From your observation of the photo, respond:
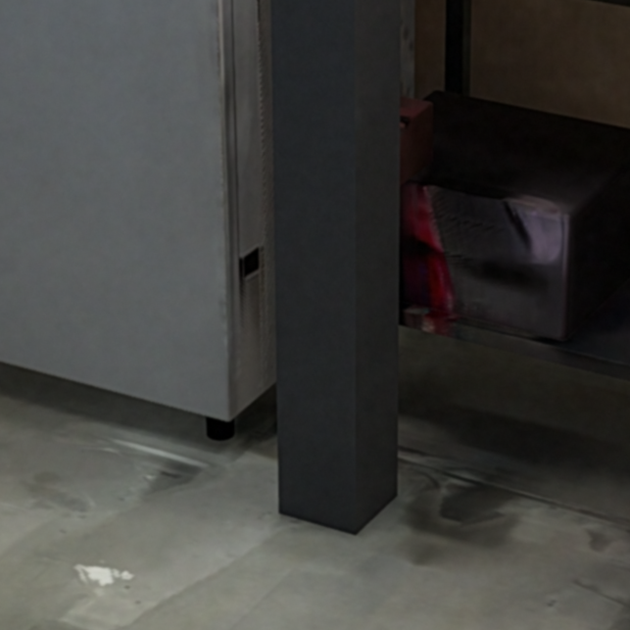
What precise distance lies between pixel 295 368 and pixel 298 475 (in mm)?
189

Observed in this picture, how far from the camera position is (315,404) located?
414.1 cm

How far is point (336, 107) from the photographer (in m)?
3.90

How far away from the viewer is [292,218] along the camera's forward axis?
402.0 centimetres

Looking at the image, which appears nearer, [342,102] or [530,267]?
[342,102]

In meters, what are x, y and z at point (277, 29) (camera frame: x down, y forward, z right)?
(-0.416, 3.896, -0.054)

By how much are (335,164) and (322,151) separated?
2.7 cm

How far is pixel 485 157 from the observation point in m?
4.31

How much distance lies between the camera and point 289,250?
404.7cm

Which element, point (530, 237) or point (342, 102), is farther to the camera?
point (530, 237)

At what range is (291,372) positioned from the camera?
414.1 cm

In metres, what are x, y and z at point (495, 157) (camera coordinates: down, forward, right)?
(-0.255, 4.308, 0.291)

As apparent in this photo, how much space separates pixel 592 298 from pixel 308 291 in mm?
492

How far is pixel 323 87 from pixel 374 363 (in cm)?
47.6

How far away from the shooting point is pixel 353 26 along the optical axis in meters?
3.83

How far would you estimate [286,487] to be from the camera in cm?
423.9

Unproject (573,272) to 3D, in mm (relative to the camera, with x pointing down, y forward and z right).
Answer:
(-66, 4160, 403)

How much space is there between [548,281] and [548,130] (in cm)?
34.8

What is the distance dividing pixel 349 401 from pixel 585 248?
1.465ft

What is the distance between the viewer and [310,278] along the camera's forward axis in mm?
4049
